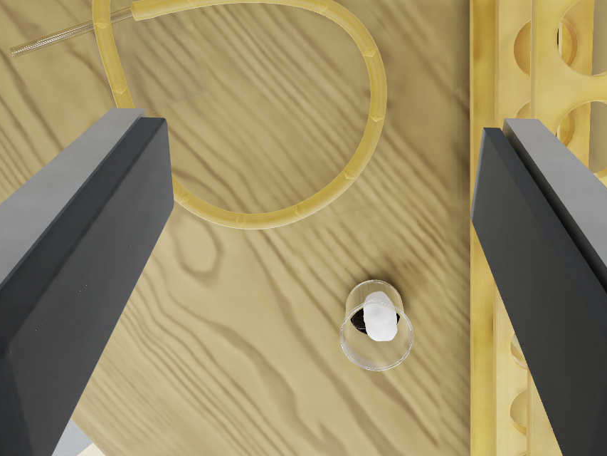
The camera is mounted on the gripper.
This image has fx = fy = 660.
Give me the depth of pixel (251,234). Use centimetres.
Approx. 39.2 centimeters.
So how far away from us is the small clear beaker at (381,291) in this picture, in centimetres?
Approx. 36.8 centimeters.
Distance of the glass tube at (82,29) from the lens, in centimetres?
Approx. 36.6 centimeters.
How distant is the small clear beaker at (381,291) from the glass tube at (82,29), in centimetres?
Approx. 21.9 centimeters.
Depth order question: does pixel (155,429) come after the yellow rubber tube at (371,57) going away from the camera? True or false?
True.
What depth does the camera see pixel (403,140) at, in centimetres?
Approx. 37.4 centimeters.
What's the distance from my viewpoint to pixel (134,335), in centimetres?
Approx. 41.2 centimeters.
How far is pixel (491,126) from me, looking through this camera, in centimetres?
Approx. 34.7 centimeters.
